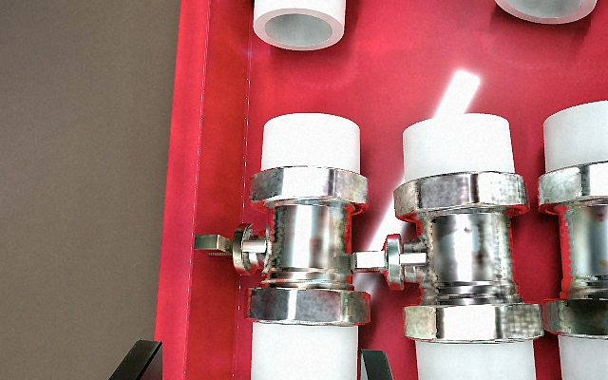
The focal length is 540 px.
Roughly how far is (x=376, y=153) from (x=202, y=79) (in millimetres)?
85

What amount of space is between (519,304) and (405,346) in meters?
0.061

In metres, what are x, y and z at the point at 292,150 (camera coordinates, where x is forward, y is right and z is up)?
(0.207, -0.005, 0.015)

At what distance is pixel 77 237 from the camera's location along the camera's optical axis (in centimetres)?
27.4

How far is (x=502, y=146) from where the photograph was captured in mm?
196

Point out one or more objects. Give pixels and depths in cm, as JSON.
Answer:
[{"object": "pipe fitting", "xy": [305, 254], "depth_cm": 20.1}]

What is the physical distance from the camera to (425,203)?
19.1cm

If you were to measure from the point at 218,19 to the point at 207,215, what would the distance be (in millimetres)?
92

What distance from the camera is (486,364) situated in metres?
0.178

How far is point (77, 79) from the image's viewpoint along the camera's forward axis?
29.4 cm

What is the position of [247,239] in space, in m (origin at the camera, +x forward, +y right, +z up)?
(0.218, -0.023, -0.020)

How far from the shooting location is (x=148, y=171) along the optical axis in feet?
0.897

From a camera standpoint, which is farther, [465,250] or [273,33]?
[273,33]

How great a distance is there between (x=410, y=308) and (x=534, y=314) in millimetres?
41

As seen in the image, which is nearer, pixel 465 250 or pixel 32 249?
pixel 465 250

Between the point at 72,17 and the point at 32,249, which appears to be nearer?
the point at 32,249

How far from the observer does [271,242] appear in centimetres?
20.9

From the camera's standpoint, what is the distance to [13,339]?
0.271 metres
